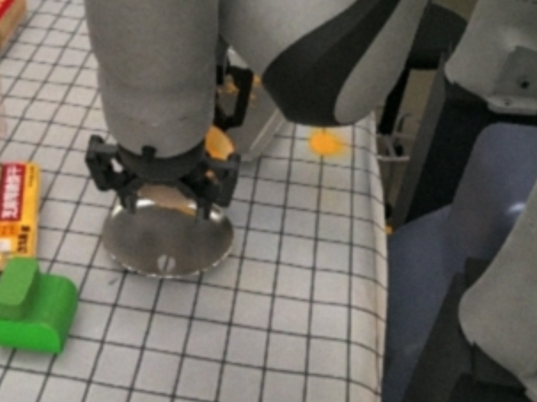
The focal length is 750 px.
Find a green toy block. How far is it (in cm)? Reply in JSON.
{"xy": [20, 291], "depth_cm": 66.4}
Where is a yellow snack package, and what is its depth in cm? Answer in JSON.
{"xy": [13, 204], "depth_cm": 79.6}
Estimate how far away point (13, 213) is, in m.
0.79
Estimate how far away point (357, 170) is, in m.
0.92
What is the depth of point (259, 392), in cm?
67.3
